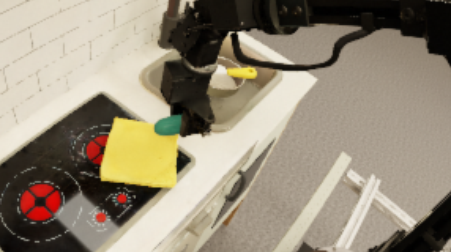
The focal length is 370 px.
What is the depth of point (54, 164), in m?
0.47
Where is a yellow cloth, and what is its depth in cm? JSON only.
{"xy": [128, 150], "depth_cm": 49.3}
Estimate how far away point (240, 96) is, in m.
0.69
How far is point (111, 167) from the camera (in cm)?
46.8
